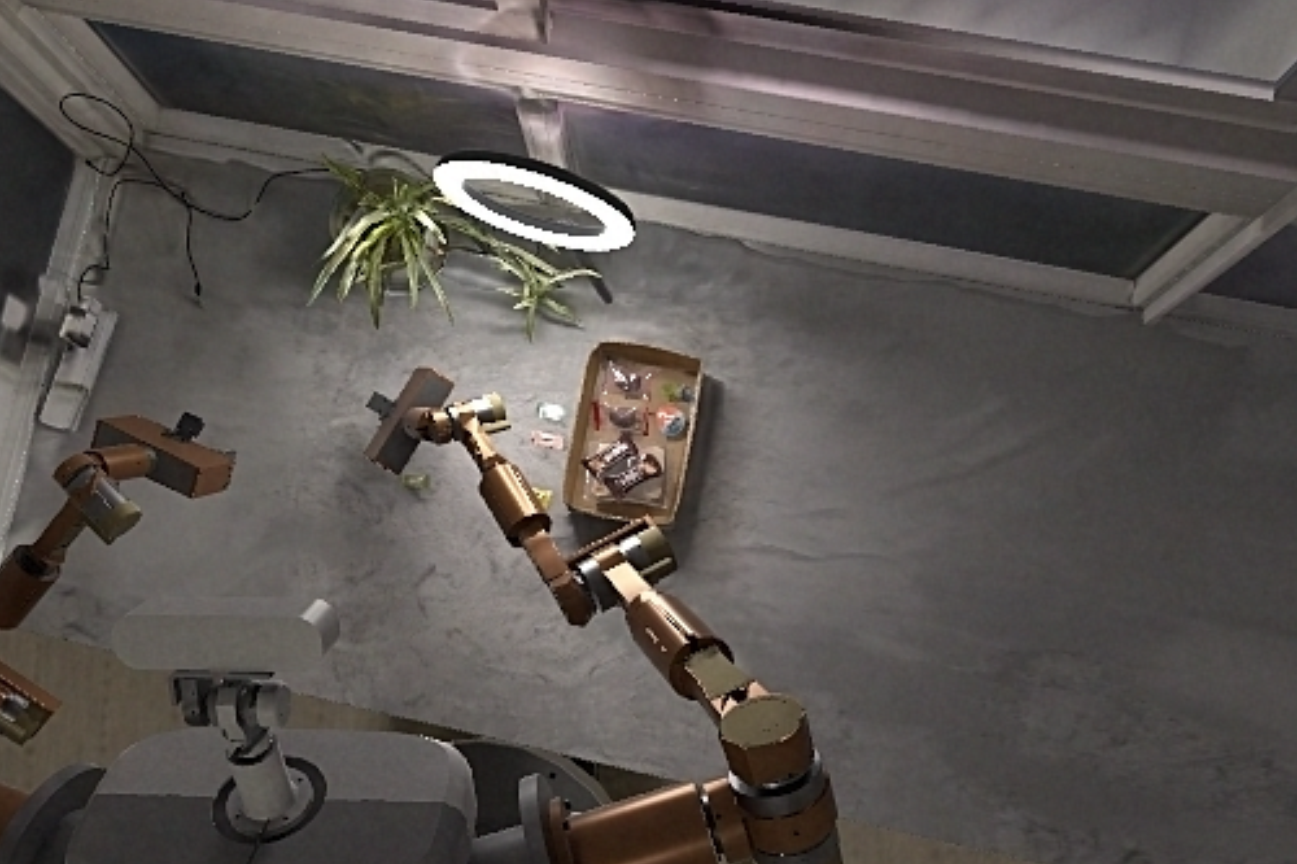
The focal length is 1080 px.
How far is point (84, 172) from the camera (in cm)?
176.4
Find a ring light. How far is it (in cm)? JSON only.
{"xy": [603, 201], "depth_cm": 126.4}
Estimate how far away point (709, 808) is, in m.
0.904
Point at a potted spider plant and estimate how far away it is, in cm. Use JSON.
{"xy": [372, 216], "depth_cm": 151.6}
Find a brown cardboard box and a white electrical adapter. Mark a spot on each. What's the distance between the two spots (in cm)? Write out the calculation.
Brown cardboard box: pixel (675, 364), depth ≈ 166.7 cm
White electrical adapter: pixel (81, 328), depth ≈ 169.8 cm
Offset across the image ≈ 93.6 cm
Depth offset = 169.8 - 166.7 = 3.1 cm
Straight-line distance = √(offset across the image² + depth offset²) = √(93.6² + 3.1²) = 93.7 cm
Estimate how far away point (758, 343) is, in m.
1.678
